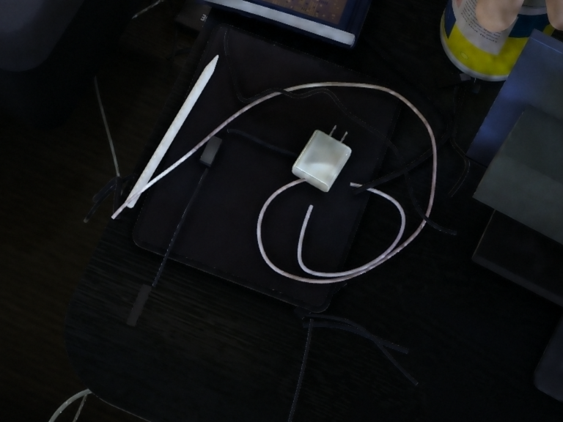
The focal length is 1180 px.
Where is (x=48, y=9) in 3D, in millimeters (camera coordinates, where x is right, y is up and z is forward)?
(-309, 266, 1561)

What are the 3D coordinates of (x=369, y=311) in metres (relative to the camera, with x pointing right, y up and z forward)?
(0.085, -0.097, 1.140)

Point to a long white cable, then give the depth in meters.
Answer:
(322, 83), 1.182 meters

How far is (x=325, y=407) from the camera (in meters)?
1.114

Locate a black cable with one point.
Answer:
(255, 97)

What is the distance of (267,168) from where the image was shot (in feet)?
3.806

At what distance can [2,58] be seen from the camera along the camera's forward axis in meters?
1.606

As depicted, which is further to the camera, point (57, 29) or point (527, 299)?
point (57, 29)

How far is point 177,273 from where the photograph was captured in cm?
114.3

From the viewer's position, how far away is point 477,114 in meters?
1.198

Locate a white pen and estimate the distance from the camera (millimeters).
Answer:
[182, 119], 1162 millimeters

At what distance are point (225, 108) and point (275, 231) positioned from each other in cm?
13.6

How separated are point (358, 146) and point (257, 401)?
0.269 meters

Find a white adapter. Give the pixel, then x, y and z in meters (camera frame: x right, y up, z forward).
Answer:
(329, 158), at (0.046, 0.051, 1.139)

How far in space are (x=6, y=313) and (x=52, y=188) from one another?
0.217 meters

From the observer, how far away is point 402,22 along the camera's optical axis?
1222 mm

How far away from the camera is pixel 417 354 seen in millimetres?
1131

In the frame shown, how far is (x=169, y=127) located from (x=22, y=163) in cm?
83.9

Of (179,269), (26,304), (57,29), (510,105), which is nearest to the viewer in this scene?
(510,105)

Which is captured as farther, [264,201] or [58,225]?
[58,225]

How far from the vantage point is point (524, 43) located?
1.113m
